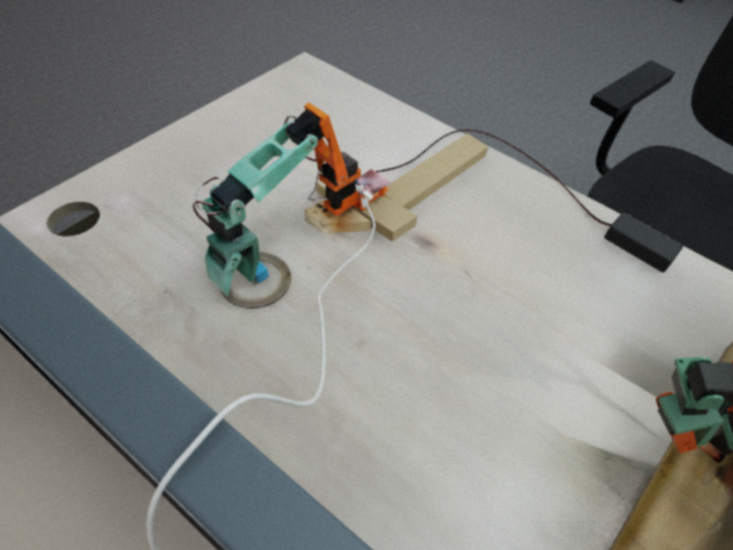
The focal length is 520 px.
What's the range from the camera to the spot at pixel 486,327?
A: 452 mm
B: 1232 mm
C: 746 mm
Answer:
C
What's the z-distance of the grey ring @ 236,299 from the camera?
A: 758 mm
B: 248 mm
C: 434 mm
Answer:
A
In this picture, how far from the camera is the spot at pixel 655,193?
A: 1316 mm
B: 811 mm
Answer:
A
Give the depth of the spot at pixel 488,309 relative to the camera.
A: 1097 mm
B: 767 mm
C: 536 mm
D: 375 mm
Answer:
B
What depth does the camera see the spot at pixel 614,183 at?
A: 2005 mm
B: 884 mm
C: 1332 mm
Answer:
C
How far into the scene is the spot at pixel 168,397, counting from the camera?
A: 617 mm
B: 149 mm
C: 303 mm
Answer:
C
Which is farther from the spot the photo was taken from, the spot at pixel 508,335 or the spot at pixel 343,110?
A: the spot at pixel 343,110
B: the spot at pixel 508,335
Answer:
A
